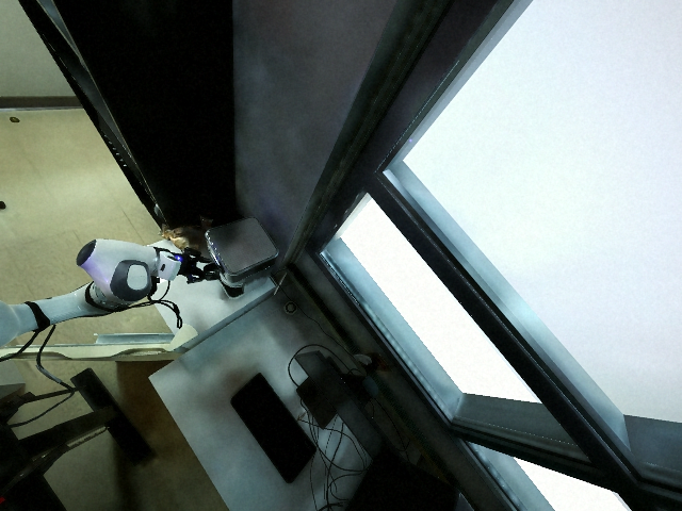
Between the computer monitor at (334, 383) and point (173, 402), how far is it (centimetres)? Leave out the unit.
71
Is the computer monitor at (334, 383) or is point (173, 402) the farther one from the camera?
point (173, 402)
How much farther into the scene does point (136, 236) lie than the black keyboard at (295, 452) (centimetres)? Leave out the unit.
71
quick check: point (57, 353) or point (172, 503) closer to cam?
point (57, 353)
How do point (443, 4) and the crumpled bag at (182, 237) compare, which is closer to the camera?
point (443, 4)
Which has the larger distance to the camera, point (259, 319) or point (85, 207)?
point (85, 207)
